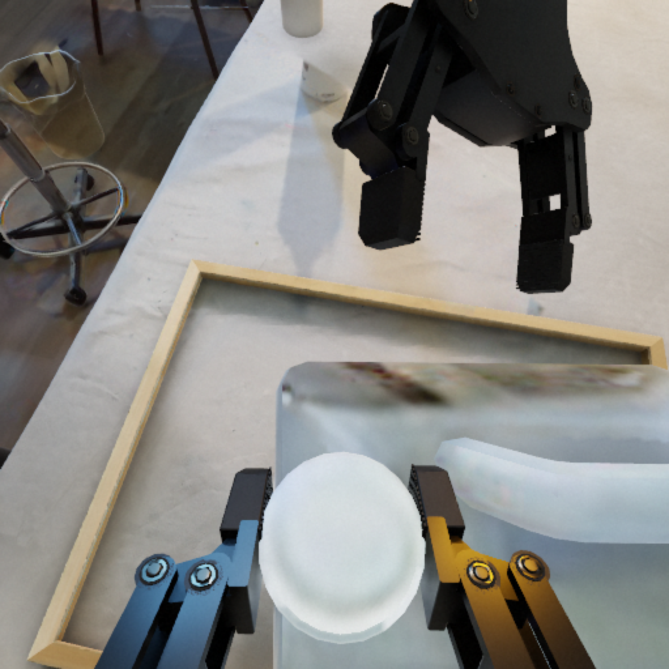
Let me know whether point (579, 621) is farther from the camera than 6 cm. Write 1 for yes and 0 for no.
1
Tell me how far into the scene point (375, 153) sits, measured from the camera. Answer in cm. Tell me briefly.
11.8 cm or so.
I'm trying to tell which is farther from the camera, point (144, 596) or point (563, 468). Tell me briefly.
Point (563, 468) is farther.
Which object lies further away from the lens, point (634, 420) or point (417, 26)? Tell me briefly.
Point (634, 420) is further.
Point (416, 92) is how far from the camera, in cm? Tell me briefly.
Roughly 11.7 cm.
